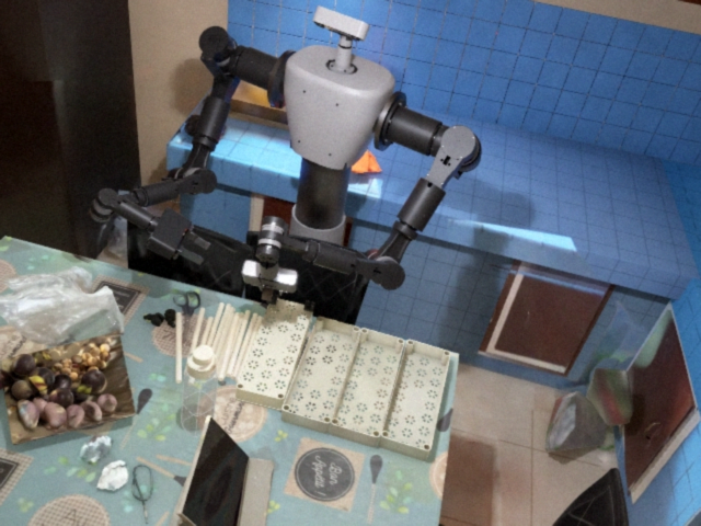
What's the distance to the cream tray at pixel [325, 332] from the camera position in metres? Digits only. 2.11
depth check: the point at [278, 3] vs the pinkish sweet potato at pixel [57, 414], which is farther point at [278, 3]
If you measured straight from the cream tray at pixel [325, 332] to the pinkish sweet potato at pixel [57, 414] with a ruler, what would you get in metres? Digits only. 0.76
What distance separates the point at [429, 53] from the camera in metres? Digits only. 2.95
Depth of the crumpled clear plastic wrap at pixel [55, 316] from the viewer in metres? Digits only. 1.91
